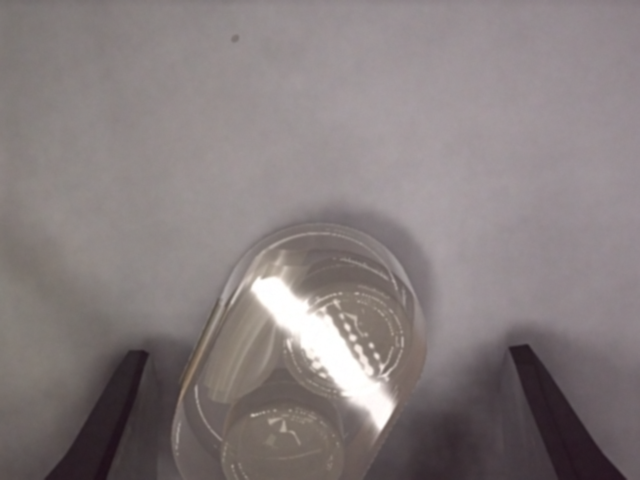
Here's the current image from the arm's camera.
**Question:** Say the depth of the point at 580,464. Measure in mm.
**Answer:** Estimated at 113 mm.

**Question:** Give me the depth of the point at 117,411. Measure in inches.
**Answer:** 4.8 in.

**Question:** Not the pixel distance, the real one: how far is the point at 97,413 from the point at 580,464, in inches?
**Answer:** Roughly 3.4 in.

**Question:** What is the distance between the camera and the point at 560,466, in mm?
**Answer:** It's roughly 112 mm from the lens.

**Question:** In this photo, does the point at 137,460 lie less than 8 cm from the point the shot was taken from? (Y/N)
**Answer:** N.

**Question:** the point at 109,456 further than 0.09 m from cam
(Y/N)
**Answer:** Y.

